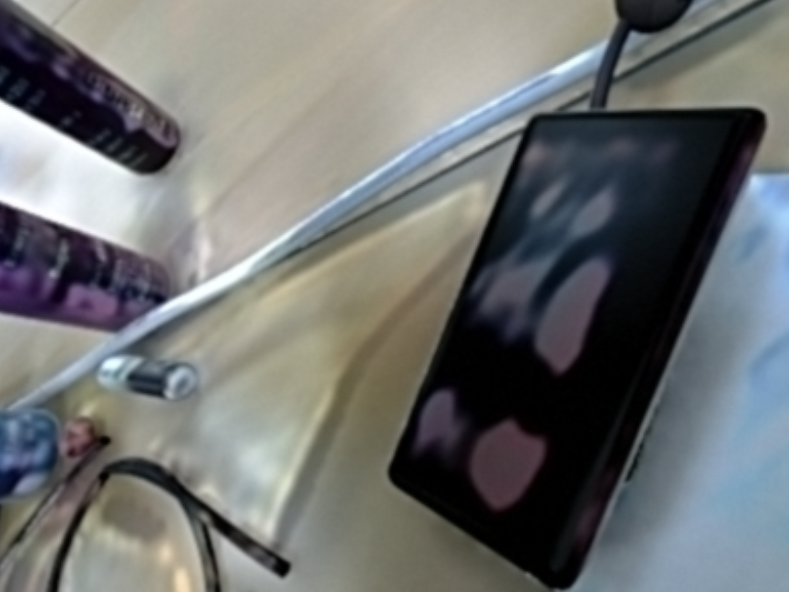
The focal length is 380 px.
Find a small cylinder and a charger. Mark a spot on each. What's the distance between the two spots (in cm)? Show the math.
Small cylinder: at (181, 382), depth ≈ 19.4 cm
Charger: at (556, 312), depth ≈ 10.4 cm
Difference in the image plane ≈ 15.9 cm
Depth difference = 19.4 − 10.4 = 9.0 cm
Total distance = √(difference in the image plane² + depth difference²) = √(15.9² + 9.0²) = 18.3 cm
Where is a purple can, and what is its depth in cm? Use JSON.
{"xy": [5, 259], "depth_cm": 17.2}
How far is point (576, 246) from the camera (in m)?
0.107
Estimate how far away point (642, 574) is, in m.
0.103
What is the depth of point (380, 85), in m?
0.217
